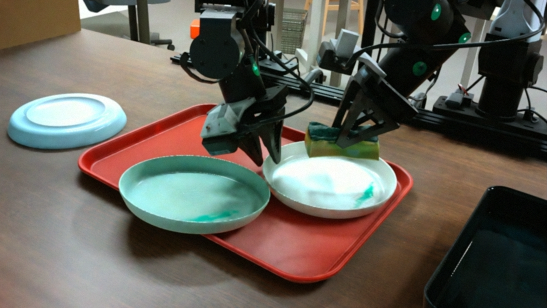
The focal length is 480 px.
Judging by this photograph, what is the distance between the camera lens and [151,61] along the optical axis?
43.60 inches

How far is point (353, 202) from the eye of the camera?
63.2 cm

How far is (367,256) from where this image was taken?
0.548 meters

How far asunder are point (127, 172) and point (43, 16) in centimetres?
79.5

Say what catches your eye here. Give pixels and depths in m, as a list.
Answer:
- light blue plate (42, 116): 0.768 m

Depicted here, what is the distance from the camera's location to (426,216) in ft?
2.049

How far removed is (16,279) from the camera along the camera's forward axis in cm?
48.5

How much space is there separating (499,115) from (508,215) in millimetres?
238

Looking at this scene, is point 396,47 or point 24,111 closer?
point 396,47

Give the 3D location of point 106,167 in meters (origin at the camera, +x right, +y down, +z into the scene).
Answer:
(-0.237, 0.019, 0.680)

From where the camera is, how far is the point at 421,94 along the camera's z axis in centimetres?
90.8

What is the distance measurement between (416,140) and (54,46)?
2.900ft

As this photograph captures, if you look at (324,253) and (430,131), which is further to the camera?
(430,131)

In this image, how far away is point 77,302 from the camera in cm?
46.4

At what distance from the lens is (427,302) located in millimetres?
430

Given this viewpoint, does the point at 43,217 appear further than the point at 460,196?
No

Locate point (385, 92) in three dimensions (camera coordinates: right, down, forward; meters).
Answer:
(0.131, -0.072, 0.561)

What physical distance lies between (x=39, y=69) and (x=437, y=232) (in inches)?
34.01
